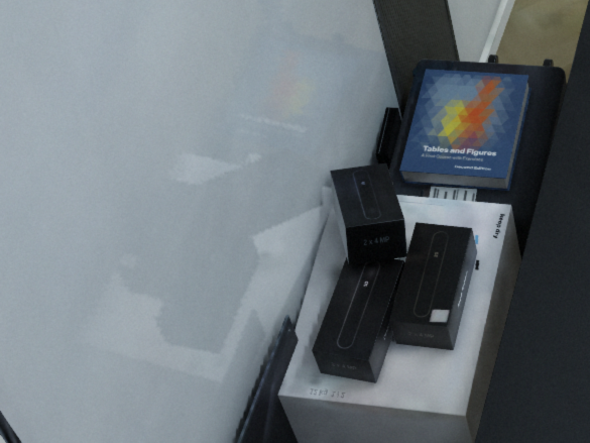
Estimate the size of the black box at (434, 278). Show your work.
Actual size ≈ 21.3 cm
Edge pixels: (418, 346), (447, 226)
Size in the image = √((447 − 418)² + (346 − 226)²) = 123 px
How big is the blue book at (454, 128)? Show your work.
Actual size ≈ 20.6 cm
Edge pixels: (411, 125), (521, 133)
Size in the image = √((521 − 411)² + (133 − 125)²) = 110 px
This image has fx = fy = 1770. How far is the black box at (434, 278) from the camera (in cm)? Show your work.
Depth = focal length × actual size / size in the image = 1770 × 21.3 / 123 = 306.5 cm
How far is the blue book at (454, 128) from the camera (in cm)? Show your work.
Depth = focal length × actual size / size in the image = 1770 × 20.6 / 110 = 331.5 cm
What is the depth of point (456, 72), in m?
3.381
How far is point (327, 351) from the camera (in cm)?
292.4
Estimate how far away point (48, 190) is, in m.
2.179
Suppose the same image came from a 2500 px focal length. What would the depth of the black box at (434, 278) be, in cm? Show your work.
Depth = focal length × actual size / size in the image = 2500 × 21.3 / 123 = 432.9 cm
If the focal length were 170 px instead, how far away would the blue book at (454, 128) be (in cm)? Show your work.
Depth = focal length × actual size / size in the image = 170 × 20.6 / 110 = 31.8 cm
